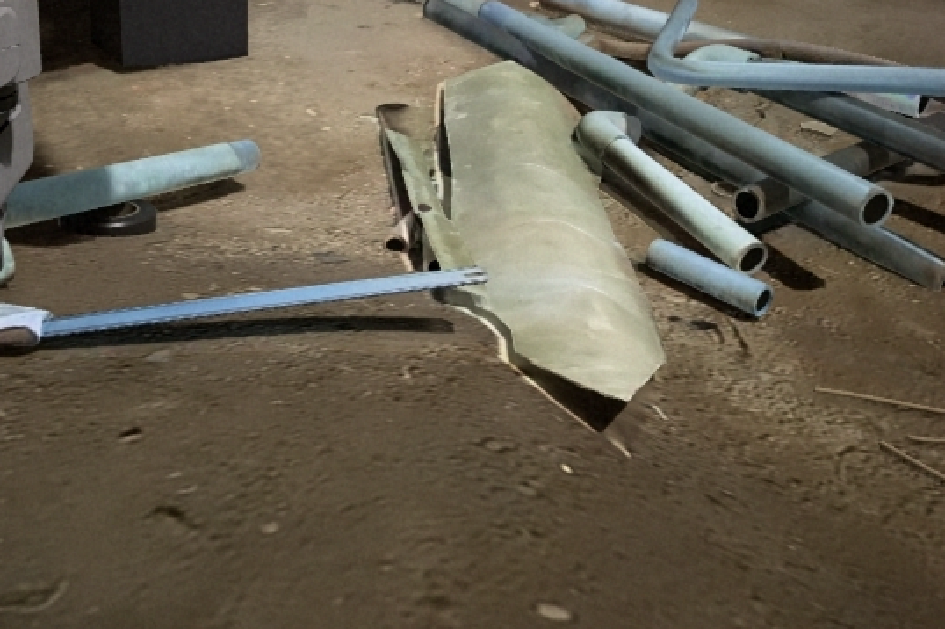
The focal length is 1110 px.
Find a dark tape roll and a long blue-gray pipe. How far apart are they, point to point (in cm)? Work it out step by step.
Dark tape roll: at (93, 220), depth ≈ 79.5 cm
Long blue-gray pipe: at (812, 185), depth ≈ 81.6 cm
Gap across the image ≈ 52.2 cm
Depth gap = 81.6 − 79.5 = 2.1 cm
Straight-line distance = √(gap across the image² + depth gap²) = √(52.2² + 2.1²) = 52.2 cm
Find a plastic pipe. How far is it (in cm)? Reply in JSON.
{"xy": [69, 197], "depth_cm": 78.6}
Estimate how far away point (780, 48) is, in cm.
115.1
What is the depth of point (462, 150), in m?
1.01
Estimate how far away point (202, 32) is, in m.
1.21
